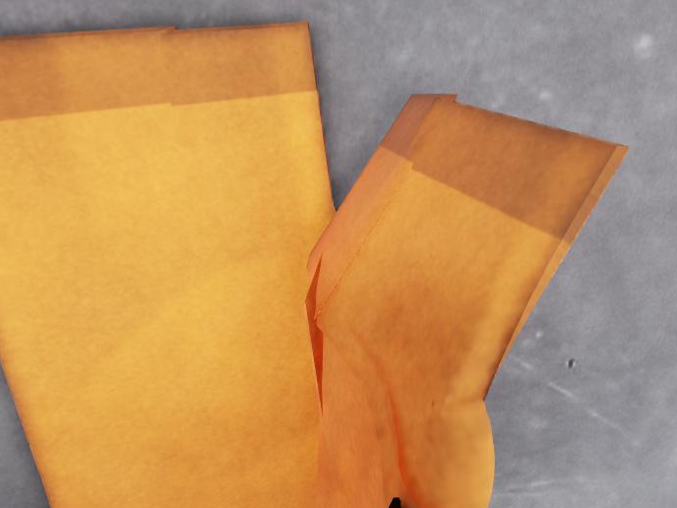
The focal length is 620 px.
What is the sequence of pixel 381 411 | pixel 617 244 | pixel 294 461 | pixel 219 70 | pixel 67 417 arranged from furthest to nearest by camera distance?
pixel 617 244
pixel 294 461
pixel 67 417
pixel 219 70
pixel 381 411

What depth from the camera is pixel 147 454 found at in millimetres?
270

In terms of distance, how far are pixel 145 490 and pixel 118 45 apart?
182 mm

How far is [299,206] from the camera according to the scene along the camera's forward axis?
0.836 feet

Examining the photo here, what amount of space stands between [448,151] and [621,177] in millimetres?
188

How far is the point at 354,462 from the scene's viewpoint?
7.30 inches

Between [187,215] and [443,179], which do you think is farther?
[187,215]

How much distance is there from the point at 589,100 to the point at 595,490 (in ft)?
0.91

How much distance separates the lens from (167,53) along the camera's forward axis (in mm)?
217

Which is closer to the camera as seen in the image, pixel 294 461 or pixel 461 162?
pixel 461 162

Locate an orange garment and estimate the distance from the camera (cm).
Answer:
(141, 261), 23.9 cm

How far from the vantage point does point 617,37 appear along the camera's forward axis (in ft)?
0.95

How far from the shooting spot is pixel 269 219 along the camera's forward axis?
0.827 ft

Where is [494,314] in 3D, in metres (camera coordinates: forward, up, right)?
(0.139, -0.014, 0.035)

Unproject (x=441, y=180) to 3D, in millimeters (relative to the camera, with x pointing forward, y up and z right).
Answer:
(177, 21, 29)

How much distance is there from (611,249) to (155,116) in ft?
0.82

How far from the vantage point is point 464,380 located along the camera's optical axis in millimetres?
135

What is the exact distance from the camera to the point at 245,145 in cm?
23.8
